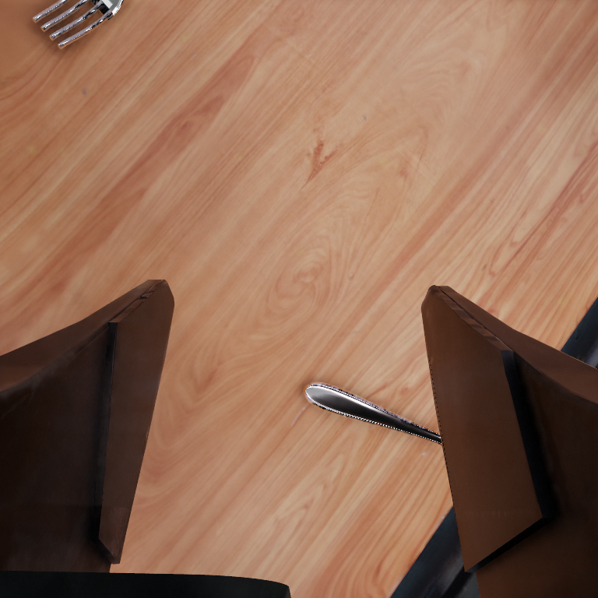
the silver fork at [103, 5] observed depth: 10.6 inches
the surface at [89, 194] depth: 10.8 inches
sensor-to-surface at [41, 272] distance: 10.6 inches
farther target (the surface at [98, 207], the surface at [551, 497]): the surface at [98, 207]
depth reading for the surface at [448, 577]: 14.1 inches
